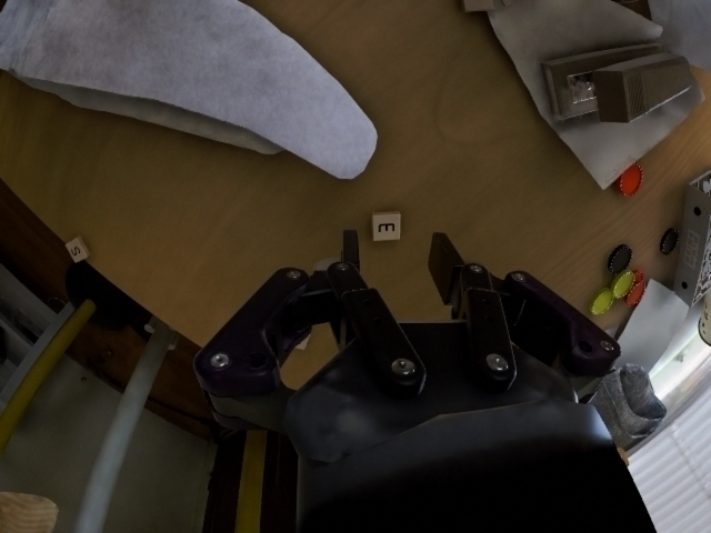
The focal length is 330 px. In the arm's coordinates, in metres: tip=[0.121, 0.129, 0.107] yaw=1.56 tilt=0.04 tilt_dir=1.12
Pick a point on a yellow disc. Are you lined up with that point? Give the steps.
Yellow disc: at (606, 300)
Spot straight below the gripper: (379, 209)
Offset right in the image ≈ 0.251 m
Offset up in the image ≈ -0.083 m
Image right, in the arm's axes = (cos(yaw), sin(yaw)) = (cos(1.56), sin(1.56)) = (0.011, 1.000)
Image up, in the arm's axes = (-sin(yaw), cos(yaw)) = (-1.000, 0.011)
Move = offset right × image right + offset up × image up = 0.251 × (0.011, 1.000) + (-0.083) × (-1.000, 0.011) = (0.086, 0.250) m
Goal = tip + move = (0.121, 0.129) + (0.086, 0.250) = (0.207, 0.379) m
Length of the move = √(0.086² + 0.250²) = 0.264 m
Lined up (within 0.02 m)? 0.264 ≥ 0.02, so no
